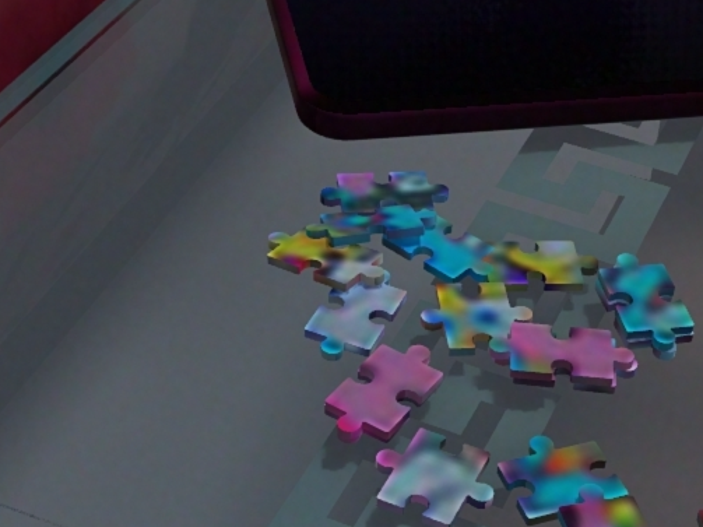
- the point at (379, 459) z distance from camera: 29.4 cm
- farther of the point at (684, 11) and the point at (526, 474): the point at (684, 11)
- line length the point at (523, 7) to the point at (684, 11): 3.8 cm
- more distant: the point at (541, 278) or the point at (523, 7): the point at (523, 7)
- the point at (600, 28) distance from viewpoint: 39.3 cm
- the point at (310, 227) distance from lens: 34.1 cm
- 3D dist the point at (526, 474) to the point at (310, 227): 7.6 cm
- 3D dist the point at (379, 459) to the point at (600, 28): 14.3 cm
